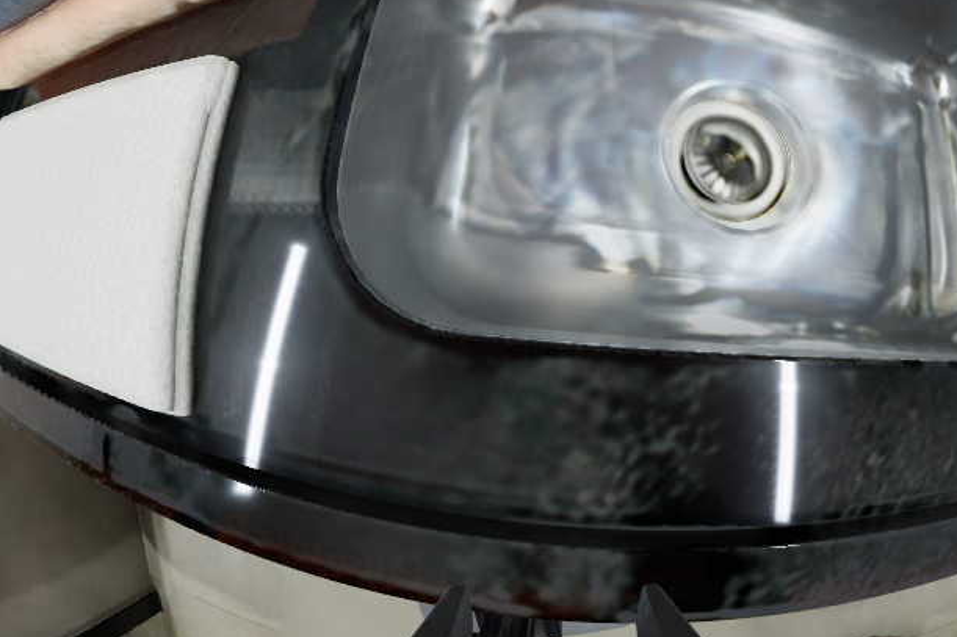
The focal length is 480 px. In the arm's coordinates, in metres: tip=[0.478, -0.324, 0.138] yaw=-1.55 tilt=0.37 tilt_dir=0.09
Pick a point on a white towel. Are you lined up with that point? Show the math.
White towel: pixel (94, 219)
Where the gripper would land: (559, 457)
Error right in the picture ≈ -0.277 m
Error up in the picture ≈ 0.115 m
Picture right, in the arm's axes = (cos(yaw), sin(yaw)) = (cos(-1.55), sin(-1.55)) = (0.021, -1.000)
Picture up, in the arm's axes = (-sin(yaw), cos(yaw)) = (1.000, 0.021)
Move = error right · picture right + error up · picture up = -0.277 · (0.021, -1.000) + 0.115 · (1.000, 0.021) = (0.109, 0.279) m
New position = tip + move = (0.478, -0.324) + (0.109, 0.279) = (0.587, -0.045) m
Distance to move = √(0.109² + 0.279²) = 0.300 m
Lined up (within 0.02 m)? 0.300 ≥ 0.02, so no
